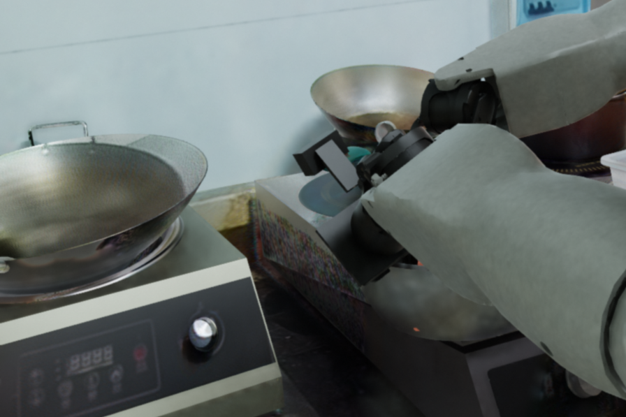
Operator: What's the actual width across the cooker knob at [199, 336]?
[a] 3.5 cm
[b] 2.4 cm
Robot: [a]
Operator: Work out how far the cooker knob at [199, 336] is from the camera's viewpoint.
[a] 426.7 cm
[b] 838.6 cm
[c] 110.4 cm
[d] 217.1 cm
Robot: [c]
